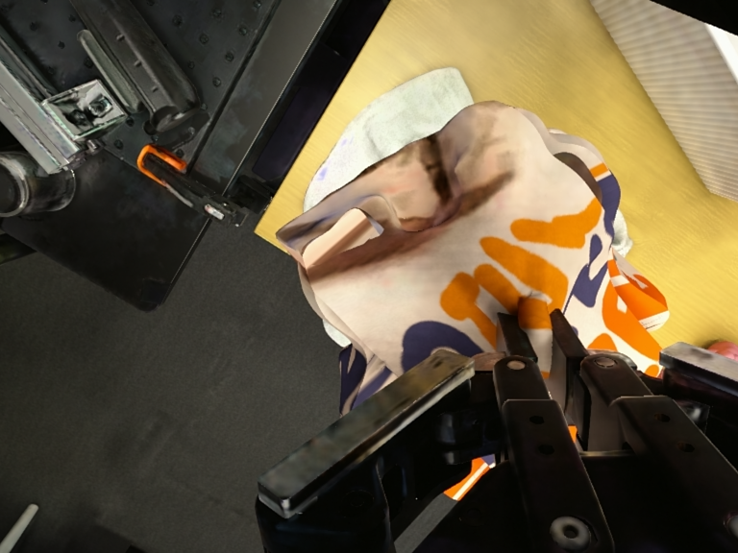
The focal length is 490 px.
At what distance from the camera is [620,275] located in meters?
0.240

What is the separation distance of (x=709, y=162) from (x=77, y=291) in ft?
4.818

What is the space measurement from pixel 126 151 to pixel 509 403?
0.485 meters

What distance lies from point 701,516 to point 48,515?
205.1 cm

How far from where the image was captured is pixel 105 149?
0.487 metres

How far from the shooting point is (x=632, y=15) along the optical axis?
355 mm

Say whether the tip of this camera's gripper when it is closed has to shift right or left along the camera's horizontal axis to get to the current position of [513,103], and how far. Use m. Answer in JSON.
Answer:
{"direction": "right", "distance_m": 0.080}

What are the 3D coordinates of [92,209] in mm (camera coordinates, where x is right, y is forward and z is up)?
(-276, 522, 67)

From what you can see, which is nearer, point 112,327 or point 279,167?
point 279,167

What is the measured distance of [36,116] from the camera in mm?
444

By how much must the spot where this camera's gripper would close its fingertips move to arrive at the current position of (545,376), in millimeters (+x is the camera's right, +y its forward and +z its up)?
(0, -17, -11)

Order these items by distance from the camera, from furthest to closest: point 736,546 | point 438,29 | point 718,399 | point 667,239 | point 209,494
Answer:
point 209,494
point 667,239
point 438,29
point 718,399
point 736,546

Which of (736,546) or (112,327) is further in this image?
(112,327)

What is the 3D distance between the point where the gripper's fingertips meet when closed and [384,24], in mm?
368

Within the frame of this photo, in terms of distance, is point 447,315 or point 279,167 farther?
point 279,167

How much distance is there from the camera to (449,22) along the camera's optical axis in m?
0.431

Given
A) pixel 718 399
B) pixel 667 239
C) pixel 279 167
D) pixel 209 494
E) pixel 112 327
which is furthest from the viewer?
pixel 209 494

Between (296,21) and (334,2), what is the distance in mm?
38

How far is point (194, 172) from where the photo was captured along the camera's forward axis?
49.9 centimetres

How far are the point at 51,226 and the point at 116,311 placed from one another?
95.4cm

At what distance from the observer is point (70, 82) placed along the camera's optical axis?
0.470 m

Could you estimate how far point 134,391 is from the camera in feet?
4.863

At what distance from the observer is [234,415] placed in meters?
1.477

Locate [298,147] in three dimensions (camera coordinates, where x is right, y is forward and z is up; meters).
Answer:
(-0.162, 1.172, 0.303)

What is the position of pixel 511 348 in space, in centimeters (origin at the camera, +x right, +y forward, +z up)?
(4.1, 13.7, -2.1)

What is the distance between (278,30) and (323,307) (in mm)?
357

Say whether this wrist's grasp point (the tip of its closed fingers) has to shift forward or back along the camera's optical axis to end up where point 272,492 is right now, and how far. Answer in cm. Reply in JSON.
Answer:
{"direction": "back", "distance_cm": 8.3}
